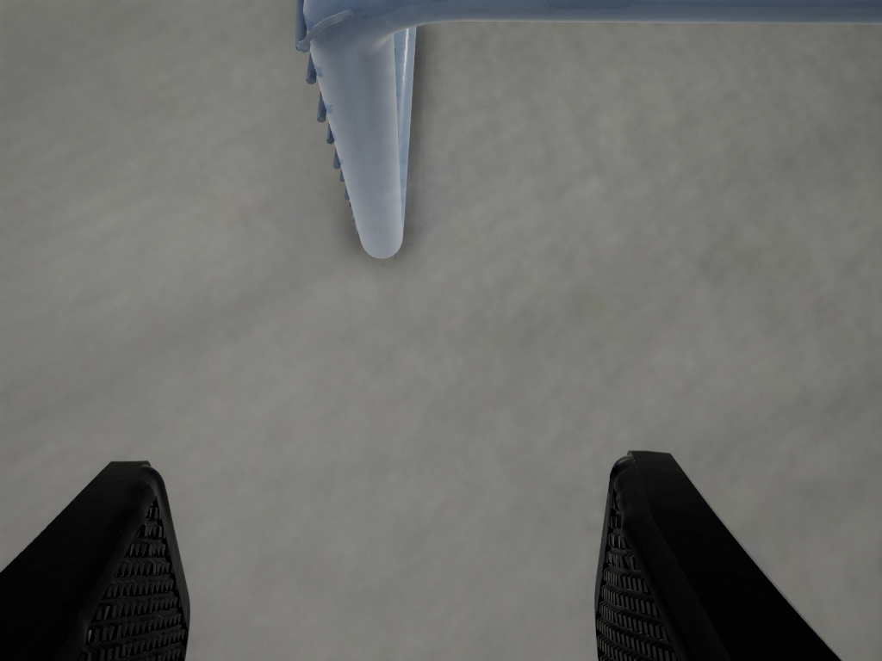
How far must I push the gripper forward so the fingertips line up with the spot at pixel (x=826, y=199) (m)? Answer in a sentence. Only counting the approach direction, the spot at pixel (x=826, y=199) is forward of the fingertip plane by 0.113 m.
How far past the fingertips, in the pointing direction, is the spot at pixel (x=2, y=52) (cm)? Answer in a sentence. Moving straight along its axis, the tool tip reaches the level of the spot at pixel (x=2, y=52) after 12.5 cm.
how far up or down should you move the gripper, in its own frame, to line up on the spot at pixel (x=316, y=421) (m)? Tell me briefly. You'd move 0.048 m down.
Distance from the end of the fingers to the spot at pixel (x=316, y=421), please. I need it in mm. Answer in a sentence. Right now, the spot at pixel (x=316, y=421) is 99 mm from the gripper tips.
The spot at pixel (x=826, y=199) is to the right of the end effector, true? Yes.
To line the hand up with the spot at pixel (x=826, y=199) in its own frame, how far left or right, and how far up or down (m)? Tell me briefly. Move 0.085 m to the right and 0.013 m down.
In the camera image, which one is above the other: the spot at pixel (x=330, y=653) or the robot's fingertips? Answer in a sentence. In the camera image, the robot's fingertips are above the spot at pixel (x=330, y=653).
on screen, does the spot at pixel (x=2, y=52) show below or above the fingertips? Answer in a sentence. In the picture, the spot at pixel (x=2, y=52) is above the fingertips.
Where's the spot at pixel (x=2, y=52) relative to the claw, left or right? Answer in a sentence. Compared with the jaws, the spot at pixel (x=2, y=52) is off to the left.
